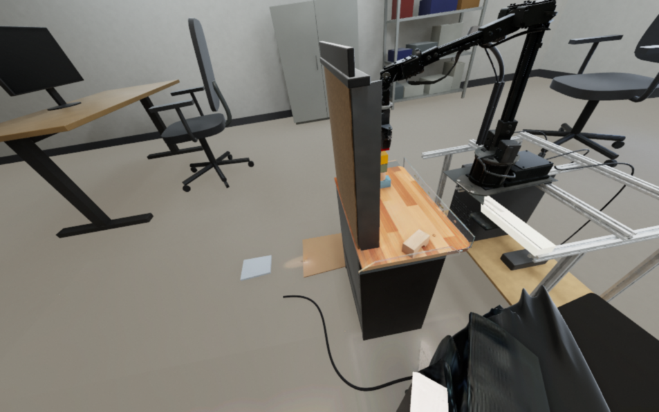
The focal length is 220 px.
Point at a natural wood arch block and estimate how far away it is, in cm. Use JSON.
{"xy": [417, 237], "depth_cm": 50.1}
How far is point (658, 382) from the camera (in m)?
0.332
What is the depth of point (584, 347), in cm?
37.4
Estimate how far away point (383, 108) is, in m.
0.548
